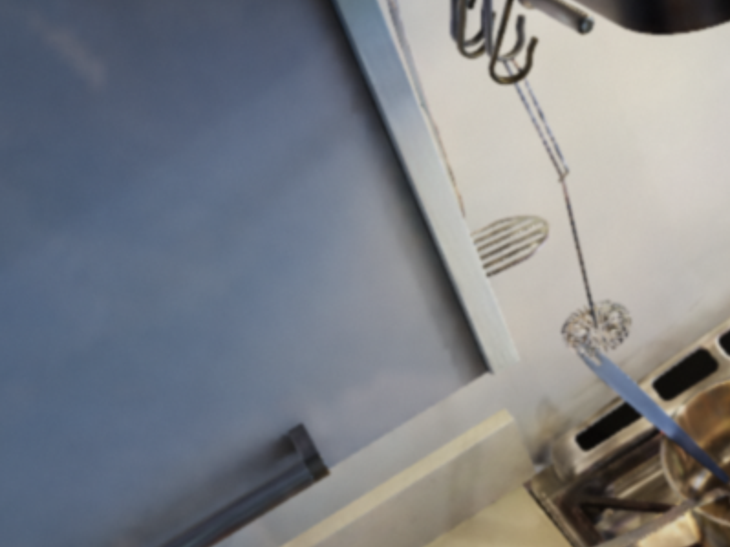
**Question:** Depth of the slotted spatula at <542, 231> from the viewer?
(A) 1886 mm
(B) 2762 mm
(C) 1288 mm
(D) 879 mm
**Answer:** (D) 879 mm

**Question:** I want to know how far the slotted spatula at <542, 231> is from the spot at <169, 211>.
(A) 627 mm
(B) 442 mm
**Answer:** (B) 442 mm

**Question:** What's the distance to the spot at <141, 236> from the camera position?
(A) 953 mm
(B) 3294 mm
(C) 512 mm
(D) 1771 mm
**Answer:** (C) 512 mm

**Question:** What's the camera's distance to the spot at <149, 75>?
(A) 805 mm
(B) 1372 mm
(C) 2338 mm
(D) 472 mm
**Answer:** (D) 472 mm

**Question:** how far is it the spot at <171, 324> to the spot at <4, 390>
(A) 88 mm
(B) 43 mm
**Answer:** (A) 88 mm

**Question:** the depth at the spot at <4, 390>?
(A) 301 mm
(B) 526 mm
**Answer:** (B) 526 mm

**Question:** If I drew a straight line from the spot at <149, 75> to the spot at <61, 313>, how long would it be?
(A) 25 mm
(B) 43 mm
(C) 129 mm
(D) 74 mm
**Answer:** (C) 129 mm

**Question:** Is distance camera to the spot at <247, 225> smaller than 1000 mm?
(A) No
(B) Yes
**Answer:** (B) Yes

